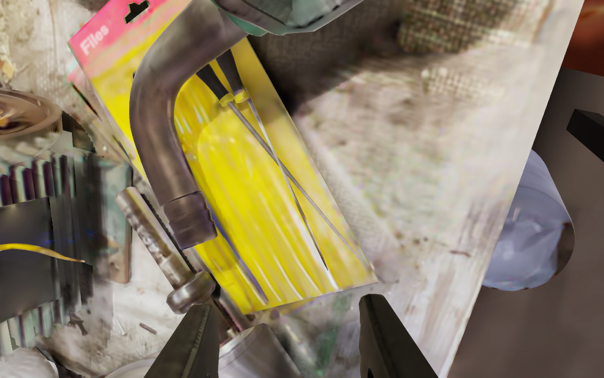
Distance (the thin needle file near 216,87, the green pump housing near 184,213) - 7 cm
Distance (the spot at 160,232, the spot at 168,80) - 11 cm
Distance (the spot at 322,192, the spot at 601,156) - 60 cm
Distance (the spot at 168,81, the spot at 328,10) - 8 cm
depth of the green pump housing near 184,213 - 20 cm
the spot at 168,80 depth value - 19 cm
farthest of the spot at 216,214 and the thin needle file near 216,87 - the spot at 216,214
